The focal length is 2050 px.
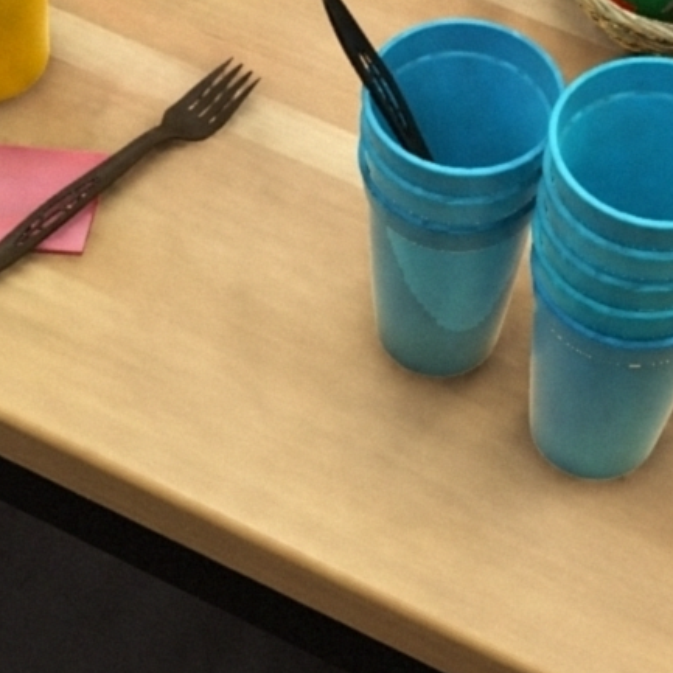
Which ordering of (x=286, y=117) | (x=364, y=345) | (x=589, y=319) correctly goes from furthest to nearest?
1. (x=286, y=117)
2. (x=364, y=345)
3. (x=589, y=319)

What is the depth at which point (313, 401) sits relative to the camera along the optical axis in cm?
85.8

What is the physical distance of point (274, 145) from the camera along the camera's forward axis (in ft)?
3.069

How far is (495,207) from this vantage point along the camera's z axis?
0.754 m

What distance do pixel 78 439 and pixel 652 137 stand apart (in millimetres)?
268

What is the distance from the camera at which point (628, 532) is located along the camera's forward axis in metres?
0.825

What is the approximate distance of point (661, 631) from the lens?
801 mm

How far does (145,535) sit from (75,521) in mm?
43

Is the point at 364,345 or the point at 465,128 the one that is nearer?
the point at 465,128

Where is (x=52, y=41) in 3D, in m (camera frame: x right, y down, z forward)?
(-0.134, -0.139, 0.968)

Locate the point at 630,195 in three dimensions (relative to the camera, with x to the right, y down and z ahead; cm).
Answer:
(11.1, -5.3, 77.2)

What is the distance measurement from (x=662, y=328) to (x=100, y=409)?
0.249 metres

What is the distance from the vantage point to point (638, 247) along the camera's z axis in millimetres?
695

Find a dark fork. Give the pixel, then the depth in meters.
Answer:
(191, 126), 0.940 meters

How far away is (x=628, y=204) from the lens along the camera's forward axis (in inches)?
30.53

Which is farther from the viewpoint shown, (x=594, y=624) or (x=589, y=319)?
(x=594, y=624)

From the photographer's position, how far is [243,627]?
73.63 inches

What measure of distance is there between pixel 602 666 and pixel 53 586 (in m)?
1.164
